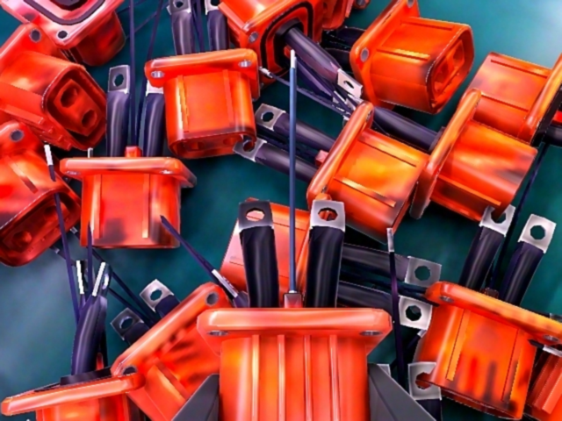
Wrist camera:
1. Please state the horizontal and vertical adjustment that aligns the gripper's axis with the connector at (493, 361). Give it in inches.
Right 2.3 in / down 0.5 in.
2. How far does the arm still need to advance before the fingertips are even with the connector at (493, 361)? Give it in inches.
1.0 in.
